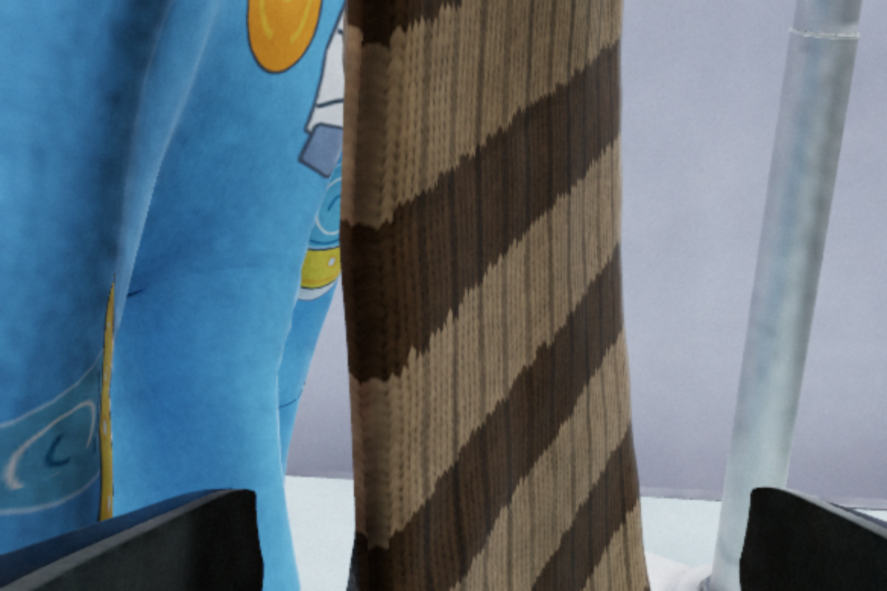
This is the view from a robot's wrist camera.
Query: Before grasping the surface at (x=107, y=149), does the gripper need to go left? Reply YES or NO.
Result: YES.
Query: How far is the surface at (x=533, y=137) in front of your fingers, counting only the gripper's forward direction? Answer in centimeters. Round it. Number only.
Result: 2
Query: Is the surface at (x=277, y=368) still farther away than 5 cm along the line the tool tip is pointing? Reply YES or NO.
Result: YES.
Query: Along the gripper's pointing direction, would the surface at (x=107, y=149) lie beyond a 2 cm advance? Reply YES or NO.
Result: YES.
